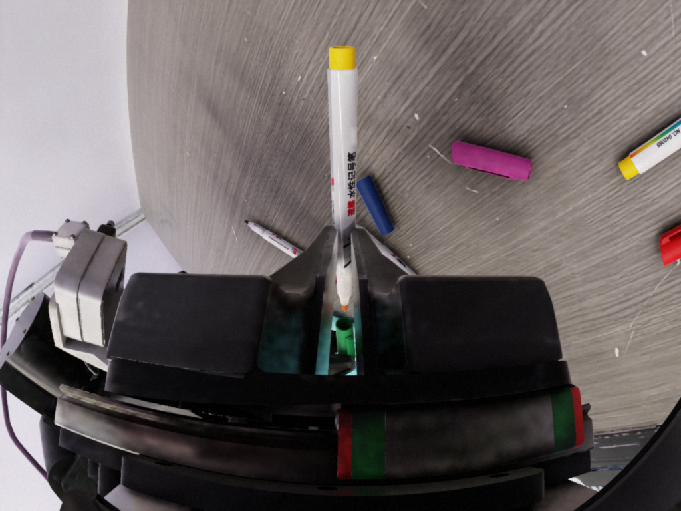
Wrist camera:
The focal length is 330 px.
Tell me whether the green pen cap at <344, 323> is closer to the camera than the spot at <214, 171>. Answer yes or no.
Yes
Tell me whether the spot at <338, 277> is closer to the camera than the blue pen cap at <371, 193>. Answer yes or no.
Yes
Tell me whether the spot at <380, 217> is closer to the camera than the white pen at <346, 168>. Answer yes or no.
No
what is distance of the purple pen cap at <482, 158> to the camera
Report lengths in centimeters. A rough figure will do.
15
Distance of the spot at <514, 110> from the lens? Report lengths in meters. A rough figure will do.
0.13
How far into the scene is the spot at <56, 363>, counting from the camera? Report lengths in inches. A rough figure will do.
6
